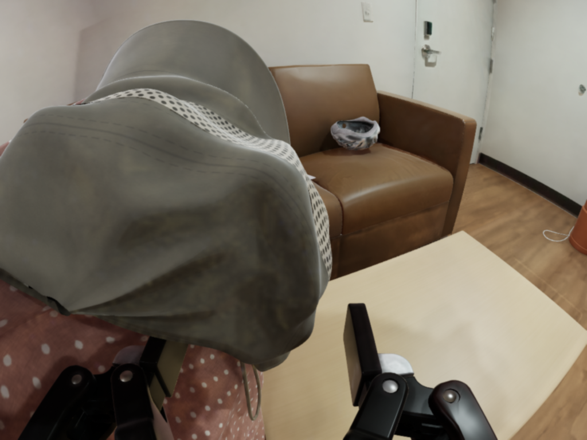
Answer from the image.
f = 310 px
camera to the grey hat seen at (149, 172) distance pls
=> 2.5 inches.
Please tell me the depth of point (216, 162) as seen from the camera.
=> 2.9 inches.
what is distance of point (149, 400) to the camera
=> 2.8 inches.
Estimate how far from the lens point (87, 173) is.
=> 2.2 inches.
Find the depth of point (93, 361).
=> 4.4 inches.
